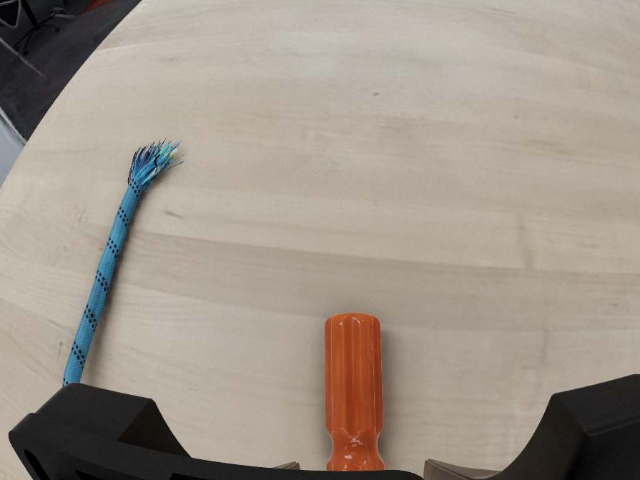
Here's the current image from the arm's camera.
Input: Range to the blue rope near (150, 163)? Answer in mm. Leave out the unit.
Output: 276
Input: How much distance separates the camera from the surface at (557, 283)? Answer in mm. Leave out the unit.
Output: 209
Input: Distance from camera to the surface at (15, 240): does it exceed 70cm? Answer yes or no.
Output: no
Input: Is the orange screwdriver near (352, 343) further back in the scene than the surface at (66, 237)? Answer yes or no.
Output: no
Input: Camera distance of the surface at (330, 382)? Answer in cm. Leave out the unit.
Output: 17.9
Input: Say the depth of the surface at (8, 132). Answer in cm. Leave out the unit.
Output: 116.4
